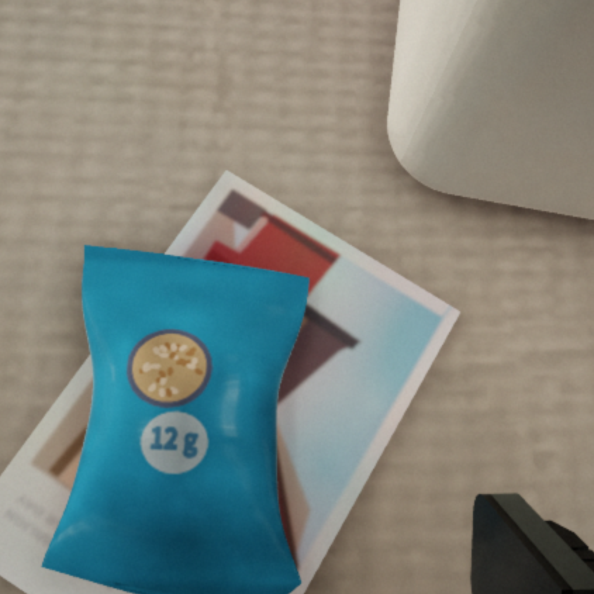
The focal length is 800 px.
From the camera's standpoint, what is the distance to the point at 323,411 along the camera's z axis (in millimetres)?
252

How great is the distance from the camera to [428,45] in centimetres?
22.7

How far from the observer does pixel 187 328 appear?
233 mm

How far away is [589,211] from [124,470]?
0.576 ft

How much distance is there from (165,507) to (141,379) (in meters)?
0.035

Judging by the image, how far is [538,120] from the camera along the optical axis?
22.6 cm

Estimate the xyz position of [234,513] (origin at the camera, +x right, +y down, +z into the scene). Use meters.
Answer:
(-0.017, 0.059, 0.221)

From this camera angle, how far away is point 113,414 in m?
0.220

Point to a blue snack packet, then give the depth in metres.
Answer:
(183,406), 0.219 metres

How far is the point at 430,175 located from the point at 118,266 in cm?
10.8

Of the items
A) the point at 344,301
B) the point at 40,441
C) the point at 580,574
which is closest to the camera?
the point at 580,574

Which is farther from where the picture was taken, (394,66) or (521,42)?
(394,66)

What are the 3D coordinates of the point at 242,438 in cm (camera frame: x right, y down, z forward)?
(-1.5, 3.9, 22.2)

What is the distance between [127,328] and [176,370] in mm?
21

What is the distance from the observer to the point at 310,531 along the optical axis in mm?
240

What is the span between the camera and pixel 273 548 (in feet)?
0.732

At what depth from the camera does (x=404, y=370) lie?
0.852 ft

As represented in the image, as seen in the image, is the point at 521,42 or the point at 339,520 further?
the point at 339,520
